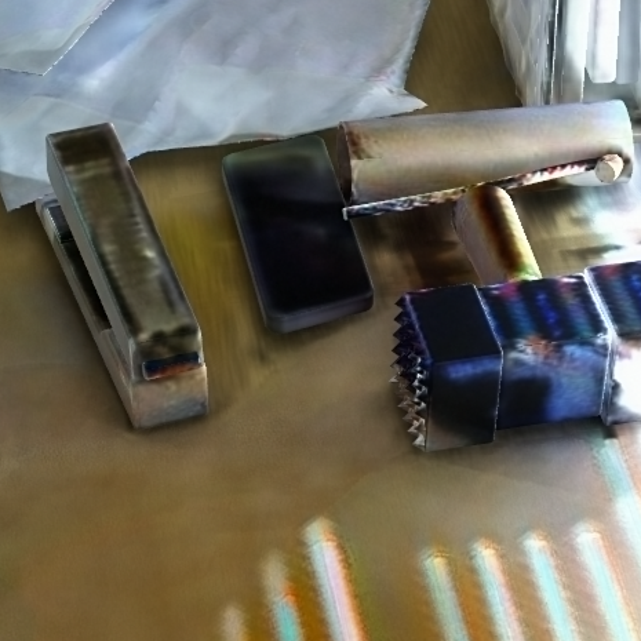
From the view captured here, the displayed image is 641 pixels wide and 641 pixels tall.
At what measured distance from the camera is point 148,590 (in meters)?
1.05

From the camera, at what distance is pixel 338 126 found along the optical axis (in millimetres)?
1224

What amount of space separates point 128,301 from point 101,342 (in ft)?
0.13

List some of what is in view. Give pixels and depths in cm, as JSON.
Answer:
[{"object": "black rectangular block", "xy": [272, 215], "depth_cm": 121.0}, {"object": "meat tenderizer", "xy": [535, 341], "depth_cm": 109.3}, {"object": "stapler", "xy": [110, 269], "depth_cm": 112.5}]

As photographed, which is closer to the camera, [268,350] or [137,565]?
[137,565]

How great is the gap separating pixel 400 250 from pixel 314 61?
117 millimetres

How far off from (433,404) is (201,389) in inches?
3.58

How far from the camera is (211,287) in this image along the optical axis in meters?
1.19

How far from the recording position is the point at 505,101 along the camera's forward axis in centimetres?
129.3

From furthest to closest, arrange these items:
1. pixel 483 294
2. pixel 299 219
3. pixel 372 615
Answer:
pixel 299 219, pixel 483 294, pixel 372 615

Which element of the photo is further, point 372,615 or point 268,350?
point 268,350

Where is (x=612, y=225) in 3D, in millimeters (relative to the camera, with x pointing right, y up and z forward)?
(123, 40, 1222)

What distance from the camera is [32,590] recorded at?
105.2 cm

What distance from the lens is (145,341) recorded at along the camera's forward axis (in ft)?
3.61

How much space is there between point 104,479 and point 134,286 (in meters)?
0.08

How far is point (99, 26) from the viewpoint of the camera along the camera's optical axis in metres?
1.31

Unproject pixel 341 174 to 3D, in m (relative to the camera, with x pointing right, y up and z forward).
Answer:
(0.009, 0.062, 1.235)

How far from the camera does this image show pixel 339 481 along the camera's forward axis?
1.10 metres
